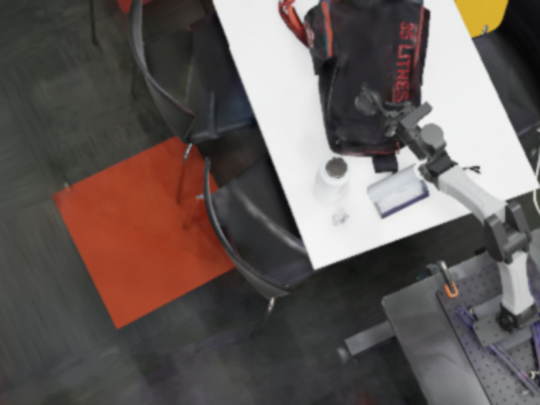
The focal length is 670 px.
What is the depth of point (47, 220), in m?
2.702
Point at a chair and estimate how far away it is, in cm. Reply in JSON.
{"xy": [197, 55], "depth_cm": 241.8}
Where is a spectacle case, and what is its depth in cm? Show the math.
Pixel: (382, 196)
Opposite edges: (374, 203), (421, 179)
Apparent size = sqrt((421 - 374)^2 + (203 - 179)^2) = 53 px
Actual size: about 16.7 cm
Distance from the camera = focal length * actual size / apparent size = 670 * 16.7 / 53 = 211.1 cm
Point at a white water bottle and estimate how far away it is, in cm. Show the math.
Pixel: (326, 192)
Opposite edges: (317, 172), (345, 186)
Apparent size = sqrt((345 - 317)^2 + (186 - 172)^2) = 31 px
Actual size: about 9.0 cm
Distance from the camera = focal length * actual size / apparent size = 670 * 9.0 / 31 = 194.5 cm
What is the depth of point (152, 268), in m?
2.686
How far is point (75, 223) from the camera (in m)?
2.707
